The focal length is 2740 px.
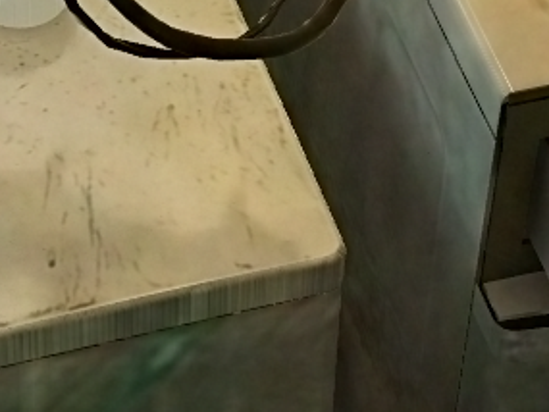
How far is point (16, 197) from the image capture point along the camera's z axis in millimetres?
1541

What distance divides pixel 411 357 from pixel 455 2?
12.70 inches

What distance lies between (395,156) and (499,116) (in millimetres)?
227

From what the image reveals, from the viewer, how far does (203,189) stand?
1.549 m

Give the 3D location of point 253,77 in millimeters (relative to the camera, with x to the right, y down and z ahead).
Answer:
(-12, -75, 1609)

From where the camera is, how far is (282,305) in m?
1.535

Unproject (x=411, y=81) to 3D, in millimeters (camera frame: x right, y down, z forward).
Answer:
(83, -75, 1662)

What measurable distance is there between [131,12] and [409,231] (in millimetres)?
607

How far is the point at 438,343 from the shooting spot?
5.624 ft

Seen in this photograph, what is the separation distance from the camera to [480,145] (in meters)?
1.550

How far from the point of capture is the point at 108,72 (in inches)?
63.31

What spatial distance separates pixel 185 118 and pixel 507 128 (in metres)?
0.194

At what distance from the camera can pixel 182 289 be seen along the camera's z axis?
1501mm

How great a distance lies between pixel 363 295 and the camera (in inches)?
73.83

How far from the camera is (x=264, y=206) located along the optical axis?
60.72 inches

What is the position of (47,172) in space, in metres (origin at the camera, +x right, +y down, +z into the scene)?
(-0.129, -0.019, 1.554)
